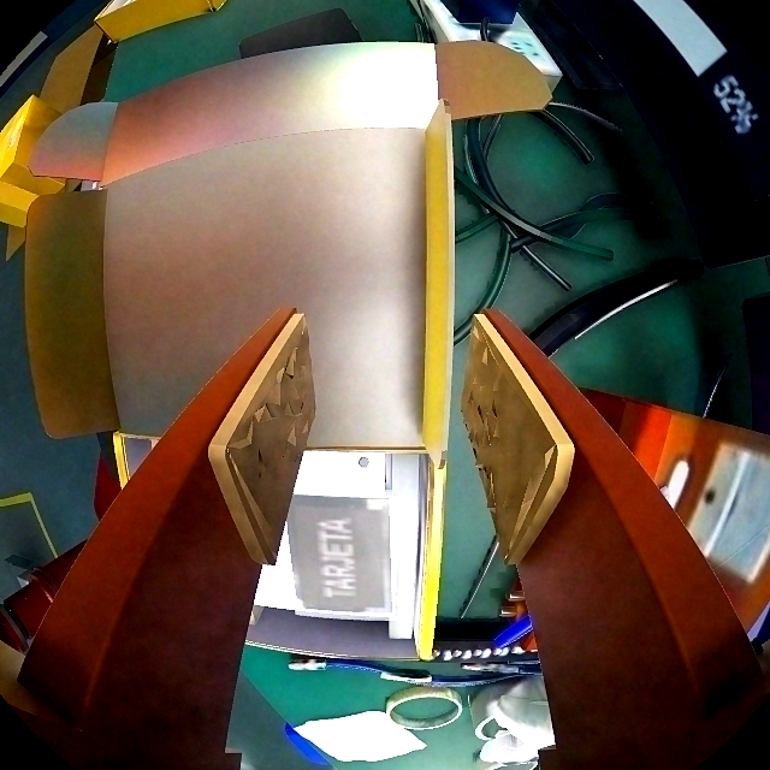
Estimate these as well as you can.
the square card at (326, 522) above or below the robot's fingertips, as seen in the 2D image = below
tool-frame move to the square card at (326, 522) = 1.4 in left; 5.5 in down; 2.4 in forward
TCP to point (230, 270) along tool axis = 3.9 in
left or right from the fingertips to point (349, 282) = left
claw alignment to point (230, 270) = 3.1 in left; 0.1 in up
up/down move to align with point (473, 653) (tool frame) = 10.8 in down
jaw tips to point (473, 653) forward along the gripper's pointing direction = 0.3 in
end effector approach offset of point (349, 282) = 3.8 in
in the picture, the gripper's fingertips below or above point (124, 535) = above
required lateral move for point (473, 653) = right
